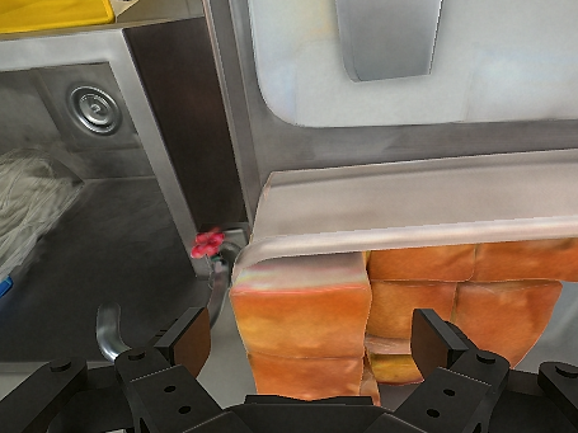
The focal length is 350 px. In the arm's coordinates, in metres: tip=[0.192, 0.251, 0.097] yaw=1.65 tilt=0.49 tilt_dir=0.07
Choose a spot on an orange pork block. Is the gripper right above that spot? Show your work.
Orange pork block: pixel (333, 286)
Spot straight below the gripper: (311, 175)
Error right in the image ~ 0.013 m
Error up in the image ~ -0.018 m
Image right, in the arm's axes = (cos(yaw), sin(yaw)) = (cos(1.65), sin(1.65)) = (-0.079, 0.997)
Image up, in the arm's axes = (-sin(yaw), cos(yaw)) = (-0.997, -0.079)
Move = error right * image right + error up * image up = 0.013 * (-0.079, 0.997) + (-0.018) * (-0.997, -0.079) = (0.017, 0.014) m
New position = tip + move = (0.192, 0.251) + (0.017, 0.014) = (0.209, 0.265) m
Distance to move = sqrt(0.017**2 + 0.014**2) = 0.022 m
Lined up (within 0.02 m)? 0.022 >= 0.02, so no
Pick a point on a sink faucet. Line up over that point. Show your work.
Sink faucet: pixel (225, 263)
Spot straight below the gripper: (311, 175)
Error right in the image ~ -0.119 m
Error up in the image ~ -0.193 m
Image right, in the arm's axes = (cos(yaw), sin(yaw)) = (cos(1.65), sin(1.65)) = (-0.079, 0.997)
Image up, in the arm's axes = (-sin(yaw), cos(yaw)) = (-0.997, -0.079)
Move = error right * image right + error up * image up = -0.119 * (-0.079, 0.997) + (-0.193) * (-0.997, -0.079) = (0.202, -0.103) m
New position = tip + move = (0.192, 0.251) + (0.202, -0.103) = (0.394, 0.148) m
Distance to move = sqrt(0.202**2 + (-0.103)**2) = 0.227 m
Lined up already (within 0.02 m)? 0.227 >= 0.02, so no
